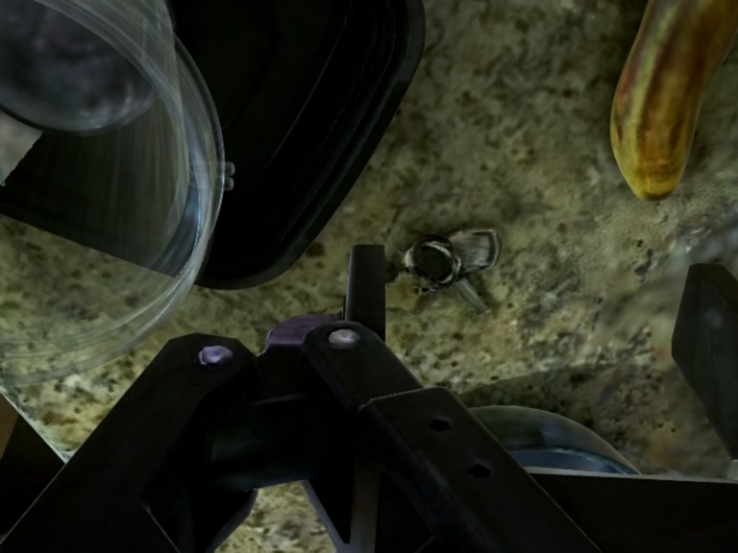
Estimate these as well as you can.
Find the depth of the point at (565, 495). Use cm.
9.6 cm.
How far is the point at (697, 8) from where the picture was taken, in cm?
31.8 cm.
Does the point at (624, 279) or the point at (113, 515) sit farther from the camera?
The point at (624, 279).
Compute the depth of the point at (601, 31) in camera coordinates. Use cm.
35.3 cm.
